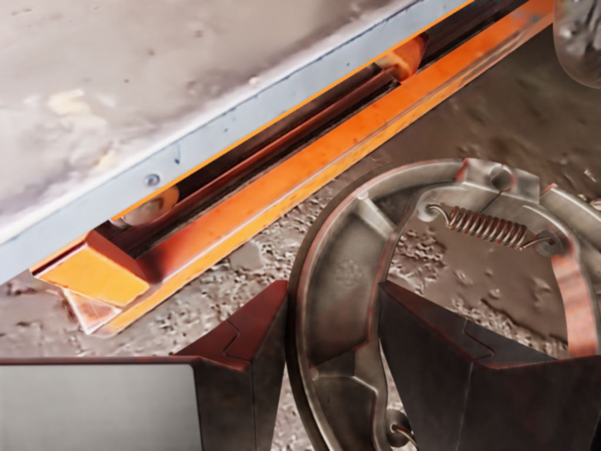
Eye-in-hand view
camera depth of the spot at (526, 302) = 0.344 m
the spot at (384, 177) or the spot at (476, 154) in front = The spot at (384, 177)
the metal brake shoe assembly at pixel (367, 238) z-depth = 0.113 m
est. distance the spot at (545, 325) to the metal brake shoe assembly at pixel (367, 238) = 0.329 m
